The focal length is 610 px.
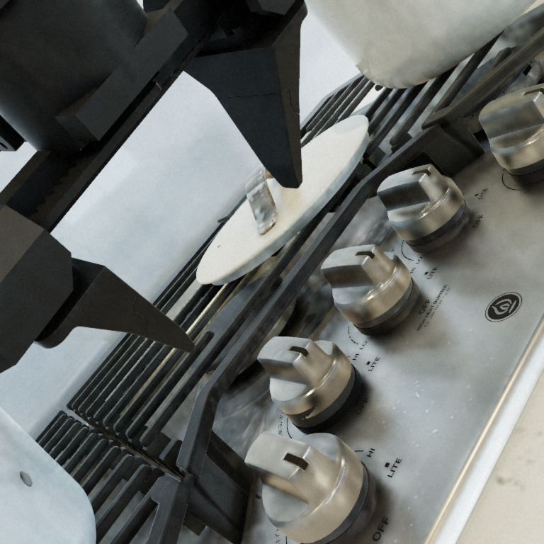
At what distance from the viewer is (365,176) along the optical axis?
470mm

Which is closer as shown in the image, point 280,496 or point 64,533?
point 280,496

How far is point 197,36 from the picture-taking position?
227 mm

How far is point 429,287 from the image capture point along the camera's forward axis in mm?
322

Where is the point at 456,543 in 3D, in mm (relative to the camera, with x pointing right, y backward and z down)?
(63, -210, 93)

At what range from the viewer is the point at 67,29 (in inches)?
6.61

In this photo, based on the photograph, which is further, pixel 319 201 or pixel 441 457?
pixel 319 201

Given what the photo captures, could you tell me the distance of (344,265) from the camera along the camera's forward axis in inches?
12.44

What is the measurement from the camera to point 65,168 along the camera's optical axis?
19.7cm

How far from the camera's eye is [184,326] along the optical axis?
501 millimetres

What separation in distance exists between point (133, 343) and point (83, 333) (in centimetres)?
14.5

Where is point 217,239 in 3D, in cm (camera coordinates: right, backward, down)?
(-5.2, -58.7, -3.1)

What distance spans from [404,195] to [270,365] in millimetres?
124

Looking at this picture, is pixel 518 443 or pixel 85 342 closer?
pixel 518 443

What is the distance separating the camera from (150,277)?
0.75 m

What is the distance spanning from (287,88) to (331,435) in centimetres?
14.1

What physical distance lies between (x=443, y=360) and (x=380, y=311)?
4.9cm
